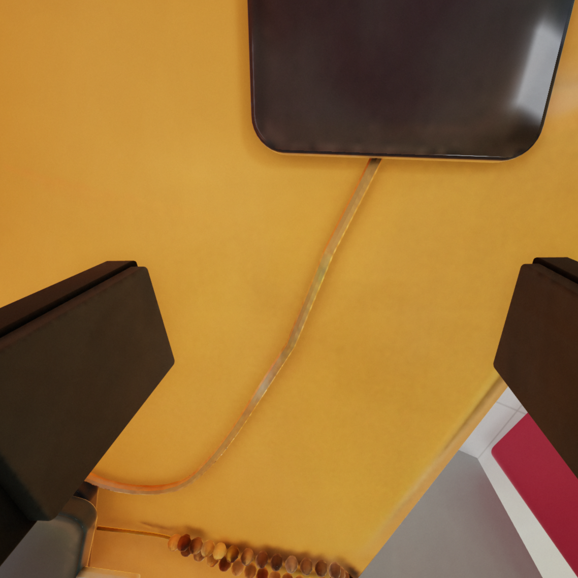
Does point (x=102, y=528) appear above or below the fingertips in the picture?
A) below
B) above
A)

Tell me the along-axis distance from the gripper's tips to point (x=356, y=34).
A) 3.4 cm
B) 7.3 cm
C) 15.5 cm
A)

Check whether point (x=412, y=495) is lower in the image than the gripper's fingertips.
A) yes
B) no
A)

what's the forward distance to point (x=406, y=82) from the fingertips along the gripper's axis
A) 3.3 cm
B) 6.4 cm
A)

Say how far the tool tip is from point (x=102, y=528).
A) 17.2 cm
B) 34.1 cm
A)

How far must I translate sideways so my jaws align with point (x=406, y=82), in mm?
right by 19 mm

